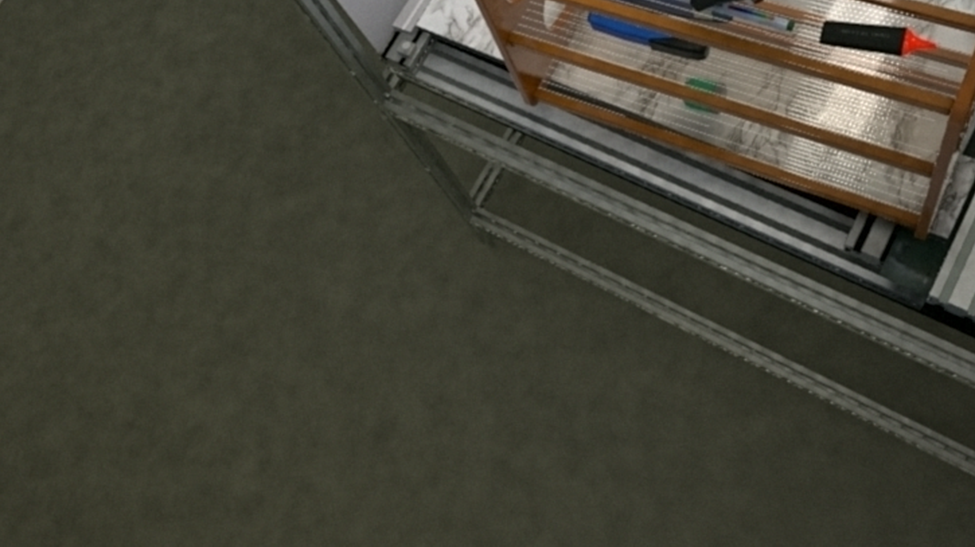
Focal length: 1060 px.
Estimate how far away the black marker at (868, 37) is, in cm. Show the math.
Actual span ≈ 9.5 cm
Endpoints: (820, 32), (935, 45)
Span in pixels = √((935 − 820)² + (45 − 32)²) = 116 px
Depth = focal length × actual span / span in pixels = 1060 × 9.5 / 116 = 86.8 cm
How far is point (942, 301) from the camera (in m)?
1.13
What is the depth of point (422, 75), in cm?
145.7
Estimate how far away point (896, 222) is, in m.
1.17
